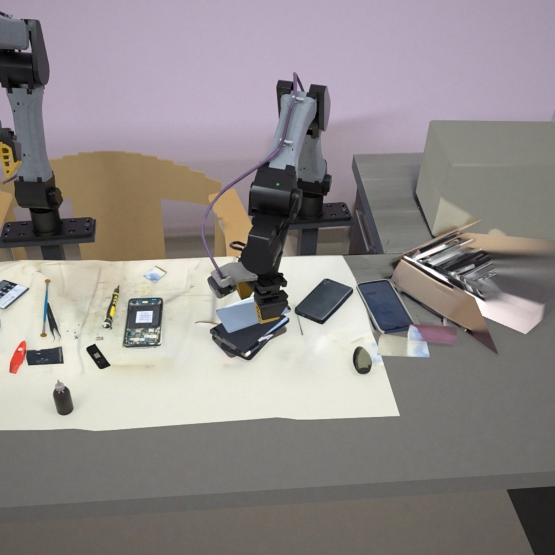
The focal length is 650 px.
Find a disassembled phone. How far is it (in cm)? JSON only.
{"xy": [149, 317], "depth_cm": 128.7}
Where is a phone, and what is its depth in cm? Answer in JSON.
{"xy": [386, 313], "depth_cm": 131.5}
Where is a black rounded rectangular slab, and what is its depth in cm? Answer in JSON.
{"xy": [308, 308], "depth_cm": 131.8}
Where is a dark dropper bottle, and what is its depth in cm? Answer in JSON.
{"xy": [65, 408], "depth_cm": 108.3}
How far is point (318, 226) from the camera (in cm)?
157.9
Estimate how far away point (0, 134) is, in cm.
106.4
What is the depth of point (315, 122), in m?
1.25
